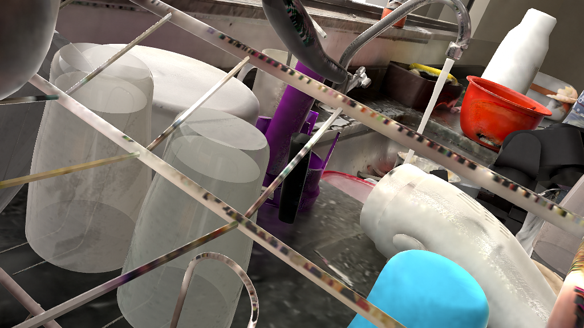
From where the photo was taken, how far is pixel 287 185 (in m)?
0.42

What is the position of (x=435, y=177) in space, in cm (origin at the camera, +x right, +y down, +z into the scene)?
(13.3, 1.2, 48.1)

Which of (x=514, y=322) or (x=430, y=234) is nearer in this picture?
(x=514, y=322)

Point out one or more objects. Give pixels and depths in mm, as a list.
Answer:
- dark brown container (420, 95): 1148 mm
- white thermos flask (514, 60): 1419 mm
- chrome tap (461, 17): 776 mm
- orange red container (500, 114): 1013 mm

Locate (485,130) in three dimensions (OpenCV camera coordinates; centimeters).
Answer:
(38.6, -6.7, 104.0)

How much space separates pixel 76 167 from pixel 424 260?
262 mm

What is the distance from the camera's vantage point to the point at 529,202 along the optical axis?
0.436 ft

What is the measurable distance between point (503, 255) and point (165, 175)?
0.35 m

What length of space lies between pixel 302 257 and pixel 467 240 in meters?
0.34

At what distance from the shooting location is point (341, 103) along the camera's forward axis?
0.16 m

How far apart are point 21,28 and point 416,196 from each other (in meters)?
0.38

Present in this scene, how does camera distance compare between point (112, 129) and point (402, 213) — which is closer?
point (112, 129)

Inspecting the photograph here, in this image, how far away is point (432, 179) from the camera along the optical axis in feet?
1.55

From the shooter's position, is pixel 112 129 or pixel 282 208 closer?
pixel 112 129

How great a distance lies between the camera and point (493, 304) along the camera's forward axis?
0.41 m

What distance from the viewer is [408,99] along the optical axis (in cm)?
115.5

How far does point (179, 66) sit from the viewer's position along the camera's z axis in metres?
0.43

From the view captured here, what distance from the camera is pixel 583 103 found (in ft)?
3.47
